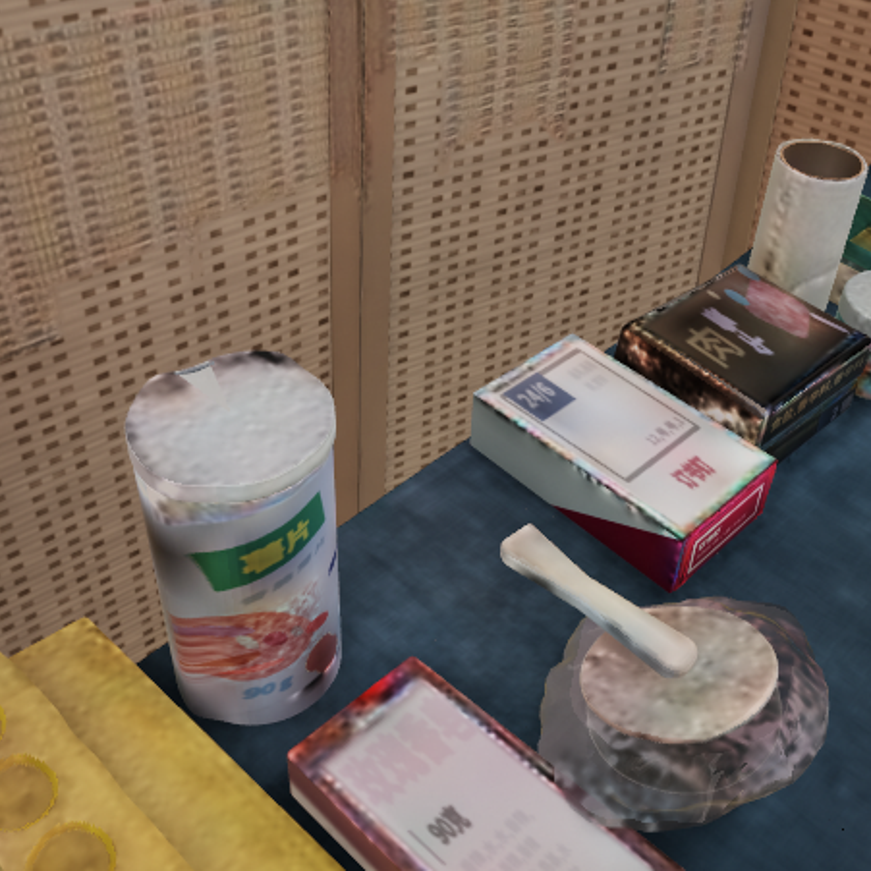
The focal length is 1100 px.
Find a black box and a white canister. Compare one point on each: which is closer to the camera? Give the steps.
Black box: pixel (732, 329), depth ≈ 52.5 cm
White canister: pixel (217, 613), depth ≈ 35.8 cm
Depths: 35.8 < 52.5
Closer to the camera: white canister
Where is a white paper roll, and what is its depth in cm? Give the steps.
Pixel: (808, 242)
Opposite edges: (763, 206), (849, 232)
Size in the image = √((849 - 763)² + (232 - 206)²) = 90 px
Physical size ≈ 4.6 cm
Distance from the camera = focal length × physical size / size in the image = 1100 × 4.6 / 90 = 56.2 cm
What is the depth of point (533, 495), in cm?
49.8
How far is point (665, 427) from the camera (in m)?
0.490
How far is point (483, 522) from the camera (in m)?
0.484
